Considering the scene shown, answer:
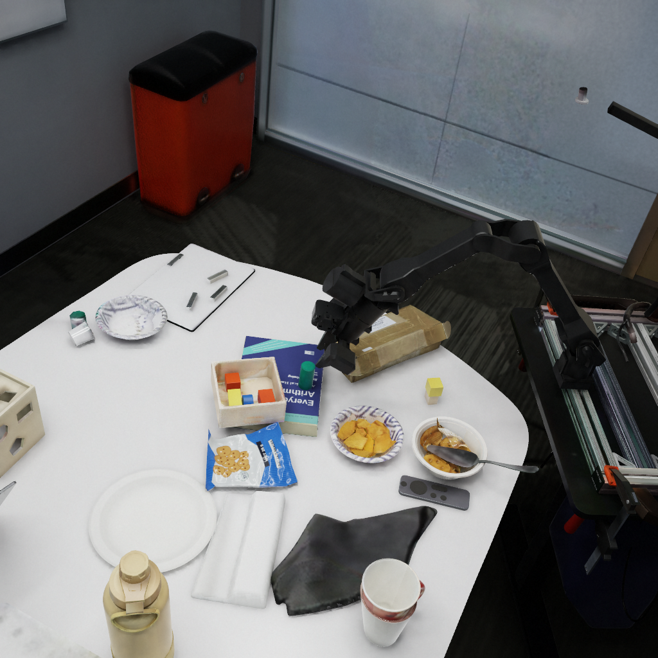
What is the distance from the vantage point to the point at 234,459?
4.724ft

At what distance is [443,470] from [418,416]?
17.0cm

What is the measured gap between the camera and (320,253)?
331.6 centimetres

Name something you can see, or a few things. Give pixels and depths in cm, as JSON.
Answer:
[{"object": "blue snack bag", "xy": [263, 458], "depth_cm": 143.2}, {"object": "wooden shape sorter cube", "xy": [26, 426], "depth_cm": 138.9}, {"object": "red bin", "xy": [198, 119], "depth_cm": 308.6}, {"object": "white plate", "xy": [181, 530], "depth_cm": 133.1}, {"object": "white cup", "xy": [382, 582], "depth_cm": 120.2}, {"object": "black cloth", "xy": [328, 577], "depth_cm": 127.6}]

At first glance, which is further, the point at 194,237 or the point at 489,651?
the point at 194,237

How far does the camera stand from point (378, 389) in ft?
5.42

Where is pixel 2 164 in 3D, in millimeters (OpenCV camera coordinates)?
(-1219, -616, 2739)

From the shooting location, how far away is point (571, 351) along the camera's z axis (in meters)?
1.45

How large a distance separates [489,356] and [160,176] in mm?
1613

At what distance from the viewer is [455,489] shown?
4.776 feet

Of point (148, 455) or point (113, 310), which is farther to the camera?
point (113, 310)

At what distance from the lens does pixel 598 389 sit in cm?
156.9

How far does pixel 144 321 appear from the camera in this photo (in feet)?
5.69

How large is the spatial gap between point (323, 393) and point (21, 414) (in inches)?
24.45

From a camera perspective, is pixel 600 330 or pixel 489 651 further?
pixel 489 651

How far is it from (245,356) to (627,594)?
1059 mm

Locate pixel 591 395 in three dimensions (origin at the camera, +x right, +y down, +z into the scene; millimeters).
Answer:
(564, 143, 1575)

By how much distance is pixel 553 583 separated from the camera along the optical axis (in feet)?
7.19
